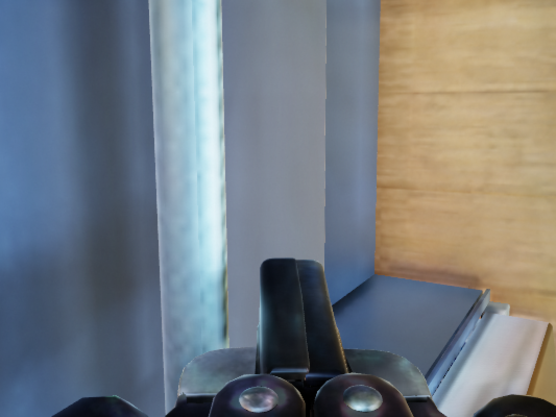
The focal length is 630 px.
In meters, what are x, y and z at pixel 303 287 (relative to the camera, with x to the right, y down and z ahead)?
(0.004, 0.014, 0.109)

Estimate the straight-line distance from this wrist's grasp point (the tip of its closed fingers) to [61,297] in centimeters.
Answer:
4.7

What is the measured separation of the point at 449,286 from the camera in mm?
928

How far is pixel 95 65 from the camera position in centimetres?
13.1

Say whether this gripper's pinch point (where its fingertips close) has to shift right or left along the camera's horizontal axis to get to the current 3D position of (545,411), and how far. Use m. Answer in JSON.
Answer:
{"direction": "right", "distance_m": 0.030}

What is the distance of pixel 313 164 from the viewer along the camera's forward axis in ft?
0.768

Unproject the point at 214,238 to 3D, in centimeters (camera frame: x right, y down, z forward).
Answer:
(-1.1, 0.5, 11.3)

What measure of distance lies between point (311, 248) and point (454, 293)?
0.705 metres

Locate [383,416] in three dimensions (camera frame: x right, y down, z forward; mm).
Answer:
(13, 25, 76)

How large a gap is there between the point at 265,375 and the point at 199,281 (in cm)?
3.3

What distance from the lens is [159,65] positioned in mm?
108

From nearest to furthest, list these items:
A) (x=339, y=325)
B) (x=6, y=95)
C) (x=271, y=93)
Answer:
(x=6, y=95), (x=271, y=93), (x=339, y=325)

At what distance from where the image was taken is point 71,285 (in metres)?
0.129

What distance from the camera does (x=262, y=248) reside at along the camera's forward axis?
0.203 metres

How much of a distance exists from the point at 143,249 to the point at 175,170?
0.046 metres

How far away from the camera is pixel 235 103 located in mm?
182

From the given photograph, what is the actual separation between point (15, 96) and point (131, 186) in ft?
0.122

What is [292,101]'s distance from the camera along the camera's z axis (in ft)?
0.705

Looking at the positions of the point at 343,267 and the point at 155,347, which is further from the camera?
the point at 343,267

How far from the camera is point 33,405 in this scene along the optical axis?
0.123 m

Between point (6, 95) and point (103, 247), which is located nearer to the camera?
point (6, 95)

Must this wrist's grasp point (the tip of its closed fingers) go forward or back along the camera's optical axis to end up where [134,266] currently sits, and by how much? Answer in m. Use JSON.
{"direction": "forward", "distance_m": 0.021}

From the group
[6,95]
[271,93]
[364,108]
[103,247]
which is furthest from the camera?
[364,108]

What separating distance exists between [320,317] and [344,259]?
27.68 inches

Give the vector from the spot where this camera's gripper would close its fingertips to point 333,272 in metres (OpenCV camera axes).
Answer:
(0.065, 0.059, 0.641)

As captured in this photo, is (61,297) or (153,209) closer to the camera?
(61,297)
